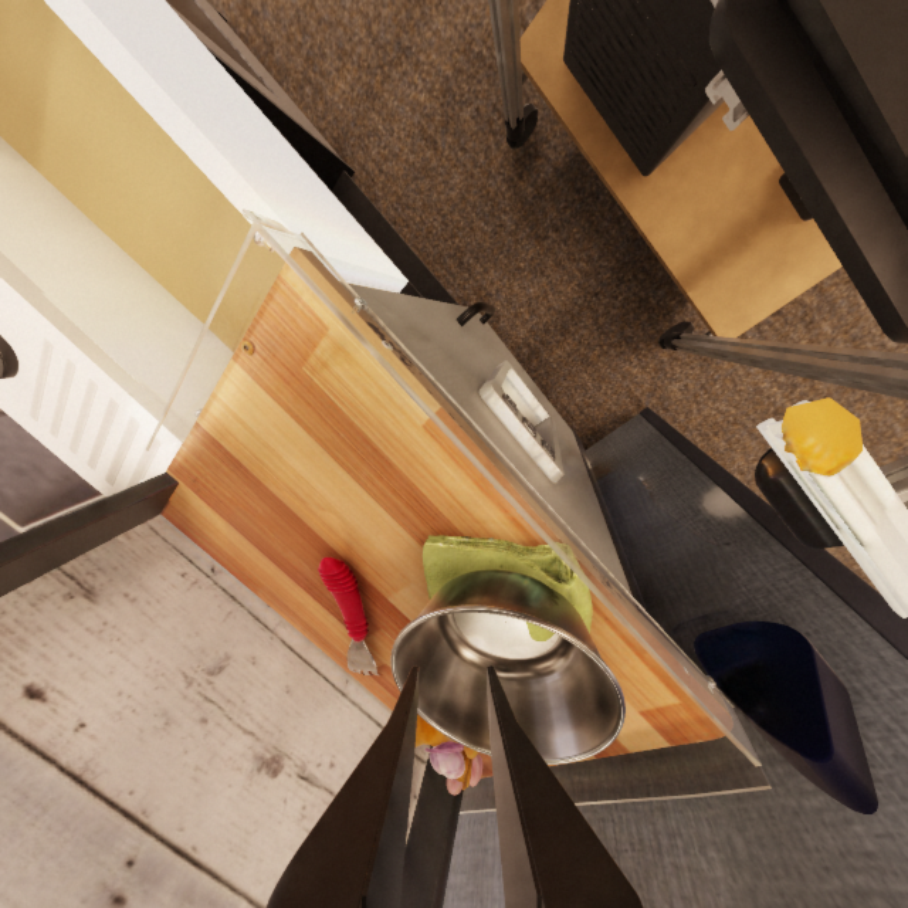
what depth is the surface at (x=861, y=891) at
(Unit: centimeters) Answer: 15.7
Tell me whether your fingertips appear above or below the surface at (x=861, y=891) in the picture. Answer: above
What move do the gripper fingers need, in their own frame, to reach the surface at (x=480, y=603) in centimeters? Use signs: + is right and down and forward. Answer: (+1.3, -2.9, +1.0)
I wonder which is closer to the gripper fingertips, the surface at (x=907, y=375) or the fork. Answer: fork
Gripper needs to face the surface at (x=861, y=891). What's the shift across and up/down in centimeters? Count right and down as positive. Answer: (+20.7, +12.4)
